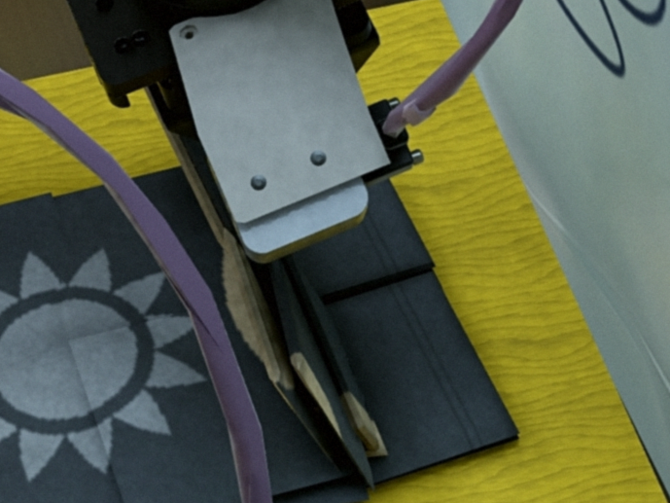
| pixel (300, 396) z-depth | 84.0 centimetres |
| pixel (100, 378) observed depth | 88.3 centimetres |
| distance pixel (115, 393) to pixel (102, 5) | 15.3 centimetres |
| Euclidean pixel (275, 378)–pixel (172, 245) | 35.4 centimetres |
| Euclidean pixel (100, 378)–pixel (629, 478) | 19.4 centimetres |
